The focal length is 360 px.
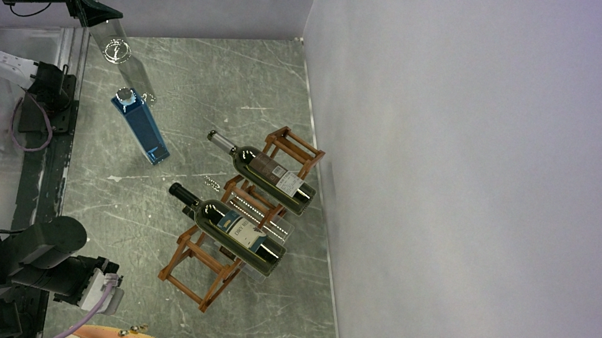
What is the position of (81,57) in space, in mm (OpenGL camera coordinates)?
(-704, 359, -1169)

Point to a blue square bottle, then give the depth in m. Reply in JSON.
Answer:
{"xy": [143, 127], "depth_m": 0.876}

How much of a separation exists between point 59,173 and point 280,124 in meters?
0.645

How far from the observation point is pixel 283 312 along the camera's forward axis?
957 mm

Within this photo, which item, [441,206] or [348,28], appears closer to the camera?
[441,206]

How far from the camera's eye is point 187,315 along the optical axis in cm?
92.2

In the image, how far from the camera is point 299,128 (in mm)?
1174

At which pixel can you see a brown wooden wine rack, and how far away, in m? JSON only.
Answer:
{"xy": [208, 260], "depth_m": 0.759}

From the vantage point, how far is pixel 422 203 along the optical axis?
19.48 inches

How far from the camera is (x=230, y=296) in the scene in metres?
0.954

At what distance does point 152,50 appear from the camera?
3.961ft

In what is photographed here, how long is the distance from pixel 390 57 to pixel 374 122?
0.402 ft

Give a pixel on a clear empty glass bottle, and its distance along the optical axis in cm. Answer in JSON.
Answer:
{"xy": [140, 80], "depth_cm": 100.0}

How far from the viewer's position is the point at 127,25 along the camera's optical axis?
4.000 feet

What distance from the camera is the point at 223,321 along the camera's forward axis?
92.9 cm

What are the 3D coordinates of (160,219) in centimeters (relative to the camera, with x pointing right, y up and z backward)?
(-38.6, -13.8, -100.4)

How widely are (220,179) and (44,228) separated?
0.584m

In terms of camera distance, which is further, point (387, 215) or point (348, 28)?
point (348, 28)

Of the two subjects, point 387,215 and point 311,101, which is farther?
point 311,101

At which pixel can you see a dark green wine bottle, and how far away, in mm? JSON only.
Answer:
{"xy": [253, 161], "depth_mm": 830}

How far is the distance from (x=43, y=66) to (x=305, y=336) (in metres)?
0.982
